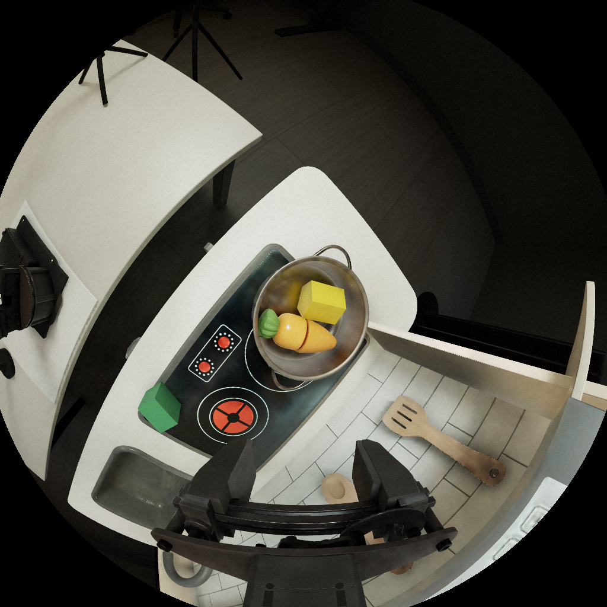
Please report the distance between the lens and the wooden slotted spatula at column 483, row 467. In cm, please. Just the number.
10.2
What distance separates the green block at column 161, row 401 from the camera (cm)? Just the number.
17.6
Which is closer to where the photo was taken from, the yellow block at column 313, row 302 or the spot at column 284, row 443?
yellow block at column 313, row 302
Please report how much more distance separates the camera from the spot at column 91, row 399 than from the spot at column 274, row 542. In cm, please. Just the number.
38.1
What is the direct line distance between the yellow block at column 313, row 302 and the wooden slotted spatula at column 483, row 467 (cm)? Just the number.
22.7
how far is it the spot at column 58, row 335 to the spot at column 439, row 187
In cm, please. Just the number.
182.2
